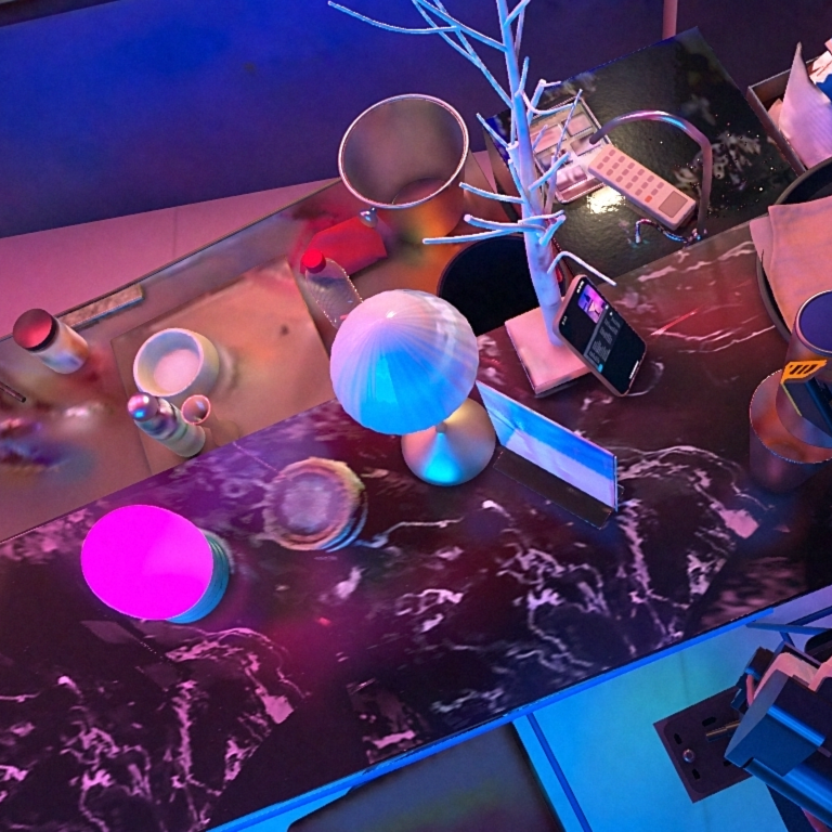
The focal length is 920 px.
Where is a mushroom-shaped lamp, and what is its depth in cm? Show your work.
Position in the image: (406, 387)
Edge pixels: (341, 404), (476, 376)
Size in pixels = √((476 - 341)² + (404 - 376)²) = 138 px
Physical size ≈ 12.8 cm
Distance = focal length × physical size / size in pixels = 920 × 12.8 / 138 = 85.3 cm
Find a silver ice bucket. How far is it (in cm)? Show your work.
Position in the image: (413, 189)
Edge pixels: (395, 233), (409, 94)
Size in pixels = √((409 - 395)² + (233 - 94)²) = 140 px
Physical size ≈ 20.6 cm
Distance = focal length × physical size / size in pixels = 920 × 20.6 / 140 = 135.4 cm
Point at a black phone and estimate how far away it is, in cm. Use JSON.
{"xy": [607, 345], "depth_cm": 100.8}
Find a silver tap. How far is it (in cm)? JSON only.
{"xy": [687, 127], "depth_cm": 95.8}
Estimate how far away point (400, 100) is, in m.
1.37
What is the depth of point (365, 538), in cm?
105.6
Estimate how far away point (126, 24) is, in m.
1.98
